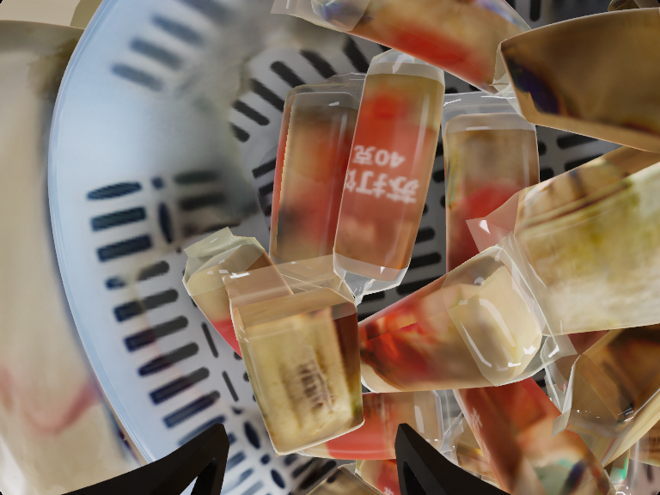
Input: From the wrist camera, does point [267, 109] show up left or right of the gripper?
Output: Left
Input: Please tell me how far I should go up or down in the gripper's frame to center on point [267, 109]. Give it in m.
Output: Up by 0.134 metres
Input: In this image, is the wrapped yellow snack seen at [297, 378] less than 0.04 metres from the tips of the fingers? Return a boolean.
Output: True
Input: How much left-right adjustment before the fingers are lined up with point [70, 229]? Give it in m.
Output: Left by 0.108 metres
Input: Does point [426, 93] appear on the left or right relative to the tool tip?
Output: Right
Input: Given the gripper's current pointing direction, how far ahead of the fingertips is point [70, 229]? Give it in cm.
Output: 1.3 centimetres
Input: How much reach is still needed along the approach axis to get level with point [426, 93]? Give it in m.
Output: 0.016 metres
